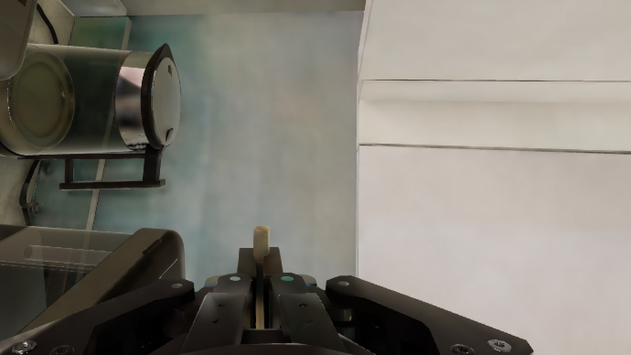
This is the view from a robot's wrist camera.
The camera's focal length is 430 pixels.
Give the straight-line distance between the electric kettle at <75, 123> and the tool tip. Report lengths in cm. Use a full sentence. The separation between the fingertips and the electric kettle at <75, 123> measures 43.7 centimeters.
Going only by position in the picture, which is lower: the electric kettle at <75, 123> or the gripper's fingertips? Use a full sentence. In the picture, the gripper's fingertips appear lower than the electric kettle at <75, 123>.
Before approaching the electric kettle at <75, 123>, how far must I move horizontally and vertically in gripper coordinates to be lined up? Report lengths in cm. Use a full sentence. It's 23.4 centimeters left and 6.0 centimeters up in the gripper's frame.
